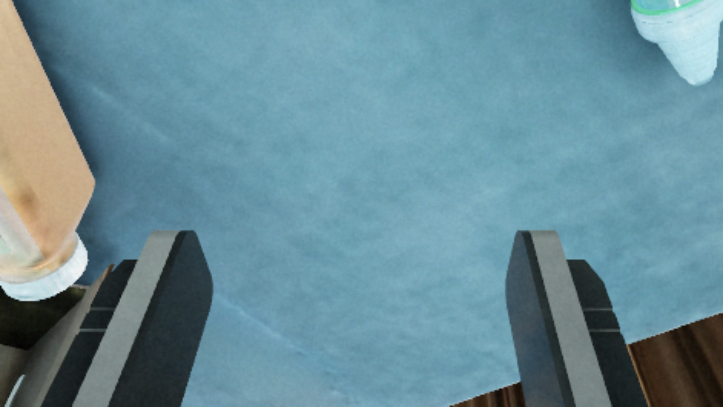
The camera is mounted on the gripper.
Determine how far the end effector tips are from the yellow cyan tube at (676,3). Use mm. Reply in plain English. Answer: Right now, the yellow cyan tube at (676,3) is 155 millimetres from the gripper tips.
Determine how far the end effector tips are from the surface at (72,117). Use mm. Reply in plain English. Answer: Right now, the surface at (72,117) is 210 millimetres from the gripper tips.
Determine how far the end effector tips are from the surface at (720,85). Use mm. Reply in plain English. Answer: Right now, the surface at (720,85) is 216 millimetres from the gripper tips.
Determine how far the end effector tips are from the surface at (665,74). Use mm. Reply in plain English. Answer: Right now, the surface at (665,74) is 196 millimetres from the gripper tips.
